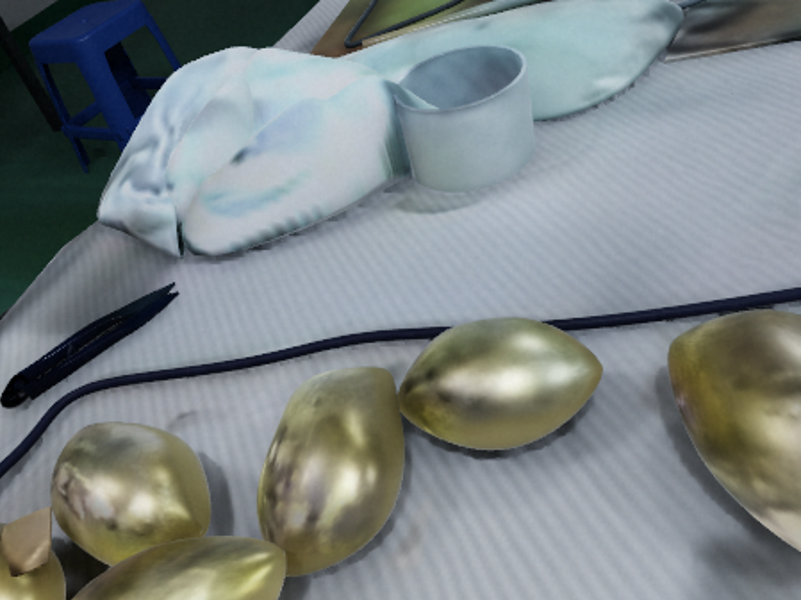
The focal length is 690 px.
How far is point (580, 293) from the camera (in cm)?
32.4
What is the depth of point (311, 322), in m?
0.36
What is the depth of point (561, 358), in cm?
24.9
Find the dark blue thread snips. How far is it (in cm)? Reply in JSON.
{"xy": [70, 349], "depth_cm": 39.3}
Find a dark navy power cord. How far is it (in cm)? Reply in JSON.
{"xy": [272, 356], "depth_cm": 34.4}
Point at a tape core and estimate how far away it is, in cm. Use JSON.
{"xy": [452, 158], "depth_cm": 39.7}
